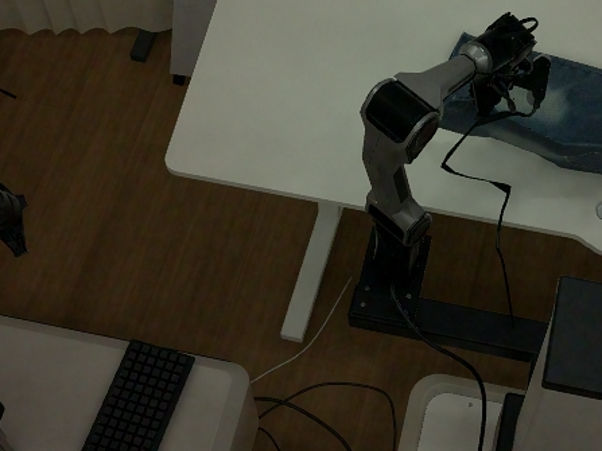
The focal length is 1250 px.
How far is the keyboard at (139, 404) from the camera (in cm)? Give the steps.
Actual size: about 13.3 cm
Endpoints: (108, 391), (170, 417)
Size in pixels = sqrt((170 - 108)^2 + (417 - 391)^2) = 67 px
Distance from the camera = focal length * actual size / size in pixels = 1250 * 13.3 / 67 = 248.1 cm
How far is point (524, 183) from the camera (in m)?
2.30
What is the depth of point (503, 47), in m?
1.85
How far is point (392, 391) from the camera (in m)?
2.84
